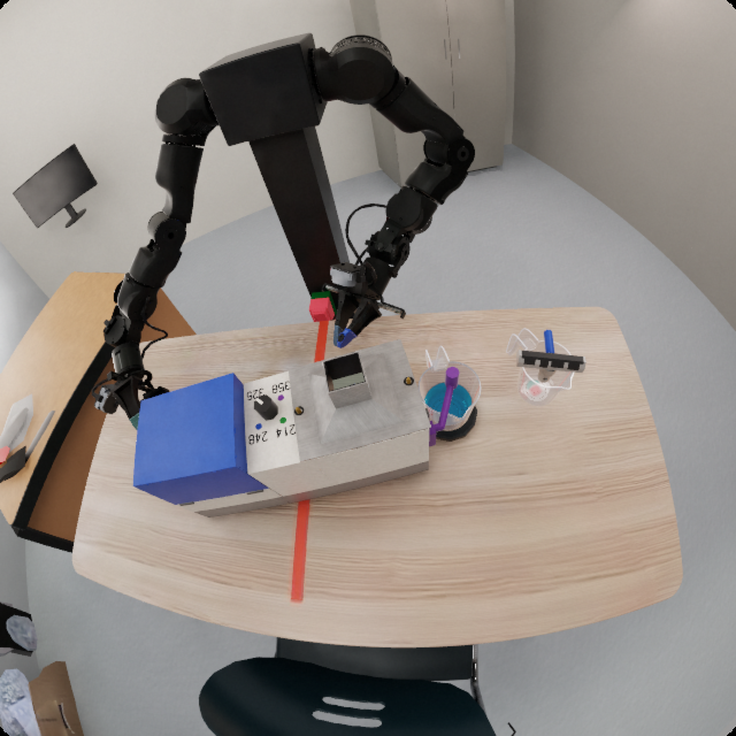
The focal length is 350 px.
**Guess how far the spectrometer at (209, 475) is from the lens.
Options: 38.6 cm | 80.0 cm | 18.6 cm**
38.6 cm

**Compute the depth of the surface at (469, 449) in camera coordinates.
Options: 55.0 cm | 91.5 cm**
55.0 cm

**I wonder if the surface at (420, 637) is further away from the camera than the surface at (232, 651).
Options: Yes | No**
No

